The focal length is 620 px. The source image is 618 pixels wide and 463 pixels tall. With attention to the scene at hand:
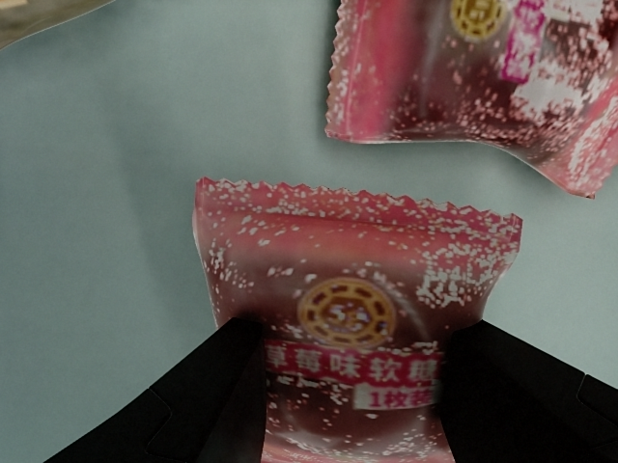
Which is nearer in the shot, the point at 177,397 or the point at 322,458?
the point at 177,397

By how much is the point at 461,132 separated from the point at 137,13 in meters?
0.077

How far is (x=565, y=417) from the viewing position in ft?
0.220

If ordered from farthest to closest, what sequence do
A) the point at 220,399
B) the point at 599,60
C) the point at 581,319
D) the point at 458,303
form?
the point at 581,319 → the point at 599,60 → the point at 458,303 → the point at 220,399

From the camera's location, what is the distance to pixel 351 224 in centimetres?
10.0

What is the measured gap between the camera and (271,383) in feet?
0.348

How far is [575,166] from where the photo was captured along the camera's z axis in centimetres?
14.2

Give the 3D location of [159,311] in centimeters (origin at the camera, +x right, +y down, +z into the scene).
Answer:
(-4.0, 2.2, 16.9)

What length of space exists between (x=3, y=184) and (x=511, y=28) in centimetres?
12.3

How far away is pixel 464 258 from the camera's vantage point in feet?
0.315

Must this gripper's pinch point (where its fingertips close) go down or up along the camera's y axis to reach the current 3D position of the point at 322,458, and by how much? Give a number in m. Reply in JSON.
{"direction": "down", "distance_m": 0.023}

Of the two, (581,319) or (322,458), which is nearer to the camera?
(322,458)

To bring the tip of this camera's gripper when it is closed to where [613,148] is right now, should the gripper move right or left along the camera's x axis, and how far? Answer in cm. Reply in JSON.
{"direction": "right", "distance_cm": 6.3}

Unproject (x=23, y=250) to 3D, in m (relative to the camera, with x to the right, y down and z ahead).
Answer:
(-0.074, 0.005, 0.161)

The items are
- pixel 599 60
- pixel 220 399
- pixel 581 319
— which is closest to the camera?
pixel 220 399

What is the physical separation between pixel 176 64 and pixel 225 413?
0.097m

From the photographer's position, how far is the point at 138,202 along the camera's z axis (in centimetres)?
15.7

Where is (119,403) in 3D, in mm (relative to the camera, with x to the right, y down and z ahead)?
(-55, 50, 179)

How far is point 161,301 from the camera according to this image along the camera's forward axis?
0.550 ft

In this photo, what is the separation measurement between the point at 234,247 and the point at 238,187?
0.40 inches

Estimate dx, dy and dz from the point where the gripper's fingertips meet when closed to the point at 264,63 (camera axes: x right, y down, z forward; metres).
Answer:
(-0.017, -0.058, 0.033)

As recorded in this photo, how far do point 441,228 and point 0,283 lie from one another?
0.400 ft

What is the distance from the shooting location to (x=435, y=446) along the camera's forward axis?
0.355 feet

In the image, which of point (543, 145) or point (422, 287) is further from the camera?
point (543, 145)

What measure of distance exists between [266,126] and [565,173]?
0.232ft

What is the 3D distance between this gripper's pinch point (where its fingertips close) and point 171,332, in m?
0.073

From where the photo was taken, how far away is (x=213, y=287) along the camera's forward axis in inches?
4.20
